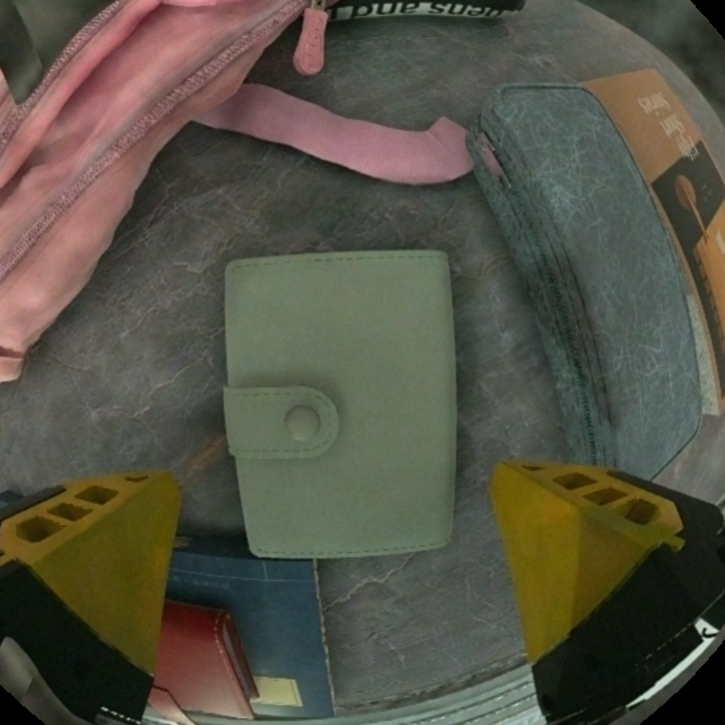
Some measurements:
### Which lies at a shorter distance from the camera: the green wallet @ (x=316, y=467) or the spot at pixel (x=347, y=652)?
green wallet @ (x=316, y=467)

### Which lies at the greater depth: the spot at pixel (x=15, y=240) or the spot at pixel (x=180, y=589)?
spot at pixel (x=180, y=589)

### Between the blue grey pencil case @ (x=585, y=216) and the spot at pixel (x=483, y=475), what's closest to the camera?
blue grey pencil case @ (x=585, y=216)

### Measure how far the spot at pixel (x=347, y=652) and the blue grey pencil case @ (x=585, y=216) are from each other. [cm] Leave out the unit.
21

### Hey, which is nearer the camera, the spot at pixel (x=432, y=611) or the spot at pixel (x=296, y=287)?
spot at pixel (x=296, y=287)

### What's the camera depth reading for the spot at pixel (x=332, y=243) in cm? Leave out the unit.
11

